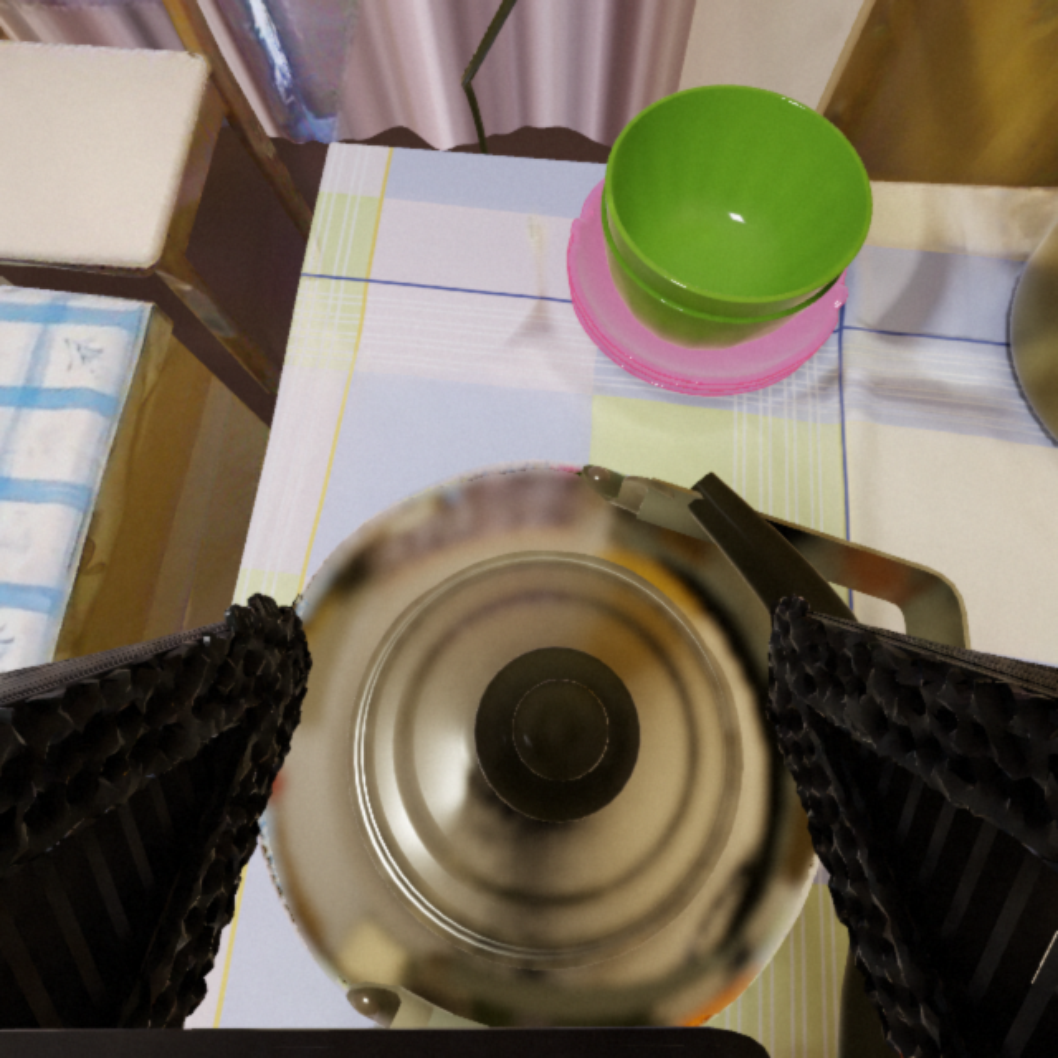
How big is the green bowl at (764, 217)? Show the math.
Physical span: about 14.9 cm
Edges: (607, 200), (872, 200)
Span in the image = 872 - 607 = 265 px
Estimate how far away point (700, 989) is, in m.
0.178
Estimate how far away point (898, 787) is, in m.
0.074
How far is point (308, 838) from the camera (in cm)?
18.3
